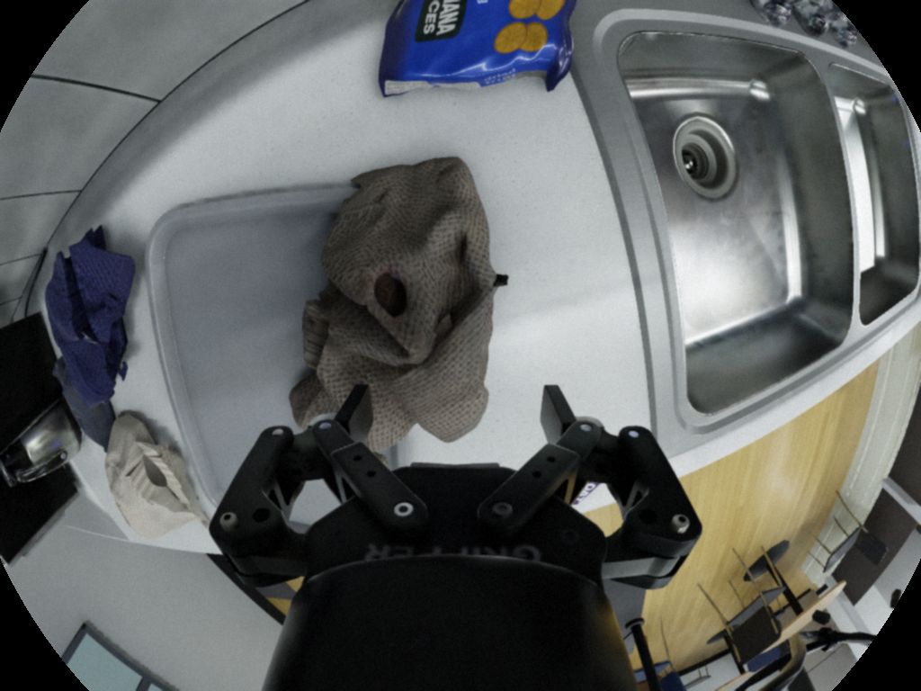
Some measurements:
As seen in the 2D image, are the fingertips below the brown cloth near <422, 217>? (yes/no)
Yes.
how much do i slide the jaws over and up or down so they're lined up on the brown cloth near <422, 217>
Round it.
The offset is 2 cm left and 9 cm up.
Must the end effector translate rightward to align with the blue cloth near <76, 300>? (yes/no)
No.
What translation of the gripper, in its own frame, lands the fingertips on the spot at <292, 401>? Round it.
15 cm left, 6 cm down and 9 cm forward in the gripper frame.
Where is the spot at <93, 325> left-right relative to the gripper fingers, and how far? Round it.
Looks like 39 cm left.
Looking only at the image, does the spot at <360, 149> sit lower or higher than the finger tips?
The spot at <360, 149> is higher in the image.
